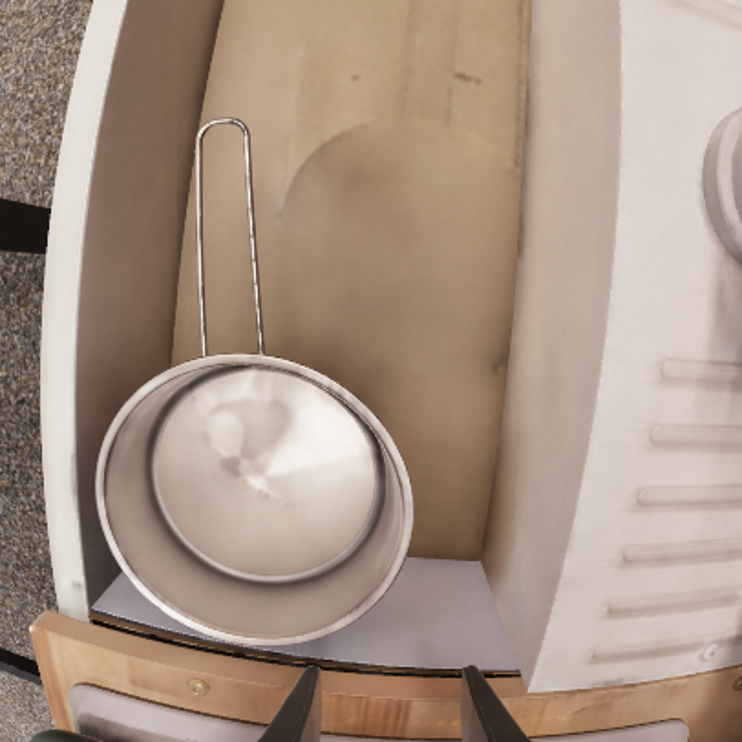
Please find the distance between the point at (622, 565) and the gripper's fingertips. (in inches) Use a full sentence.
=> Measured at the fingertips, my distance to the point at (622, 565) is 3.0 inches.
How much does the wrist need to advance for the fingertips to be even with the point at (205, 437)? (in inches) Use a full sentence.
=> Along the gripper's pointing direction, the point at (205, 437) lies ahead of the fingertips by 2.9 inches.
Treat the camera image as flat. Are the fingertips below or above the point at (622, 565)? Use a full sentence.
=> In the camera image, the fingertips are below the point at (622, 565).
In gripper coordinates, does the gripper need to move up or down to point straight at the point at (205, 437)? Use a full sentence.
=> In the end effector's frame, pointing straight at the point at (205, 437) requires the gripper to move up.
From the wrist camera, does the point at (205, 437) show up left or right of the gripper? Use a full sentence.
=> Compared with the jaws, the point at (205, 437) is off to the left.
